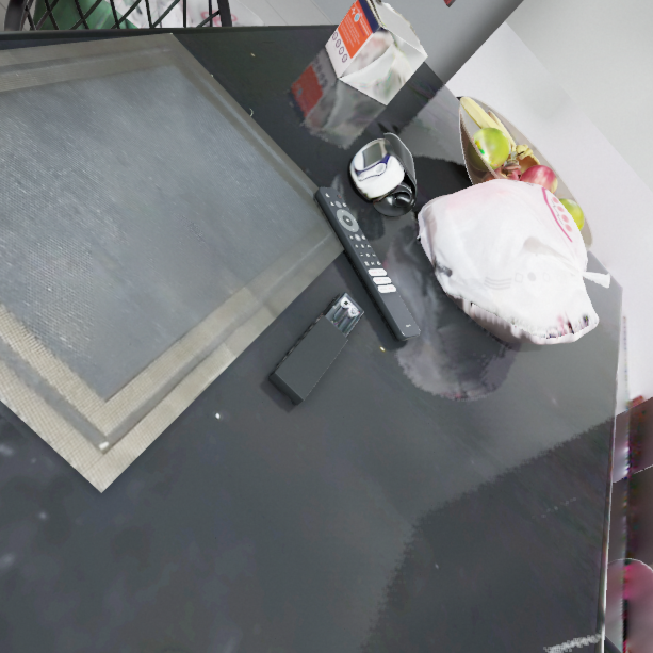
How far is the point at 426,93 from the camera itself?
4.014 ft

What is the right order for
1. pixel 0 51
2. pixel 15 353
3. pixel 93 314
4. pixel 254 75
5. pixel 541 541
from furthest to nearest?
pixel 254 75 > pixel 541 541 > pixel 0 51 > pixel 93 314 > pixel 15 353

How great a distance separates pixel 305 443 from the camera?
1.604 ft

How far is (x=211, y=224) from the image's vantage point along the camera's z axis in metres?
0.566

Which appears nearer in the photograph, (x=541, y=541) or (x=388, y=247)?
(x=541, y=541)

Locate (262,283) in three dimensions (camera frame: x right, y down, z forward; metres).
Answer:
(-0.059, -0.039, 0.564)

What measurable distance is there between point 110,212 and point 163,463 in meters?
0.215

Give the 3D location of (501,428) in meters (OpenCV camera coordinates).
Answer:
(0.202, 0.118, 0.689)

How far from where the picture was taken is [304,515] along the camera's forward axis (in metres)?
0.449

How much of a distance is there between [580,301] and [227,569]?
0.539 m

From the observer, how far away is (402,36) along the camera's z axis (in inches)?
36.91

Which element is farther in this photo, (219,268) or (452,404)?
(452,404)

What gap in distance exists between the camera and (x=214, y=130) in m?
0.656

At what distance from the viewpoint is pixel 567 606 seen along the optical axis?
0.582 meters

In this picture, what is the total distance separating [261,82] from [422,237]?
0.950ft

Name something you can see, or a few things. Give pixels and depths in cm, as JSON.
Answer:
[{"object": "grey placemat", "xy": [91, 312], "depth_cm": 43.0}, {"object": "open cardboard box", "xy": [391, 44], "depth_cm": 93.3}, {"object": "white plastic bag", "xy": [527, 237], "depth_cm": 73.1}, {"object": "large remote", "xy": [355, 237], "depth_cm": 68.6}, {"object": "small black box", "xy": [306, 353], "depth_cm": 52.7}]

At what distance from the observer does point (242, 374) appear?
0.489m

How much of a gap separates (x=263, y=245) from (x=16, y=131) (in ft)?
0.735
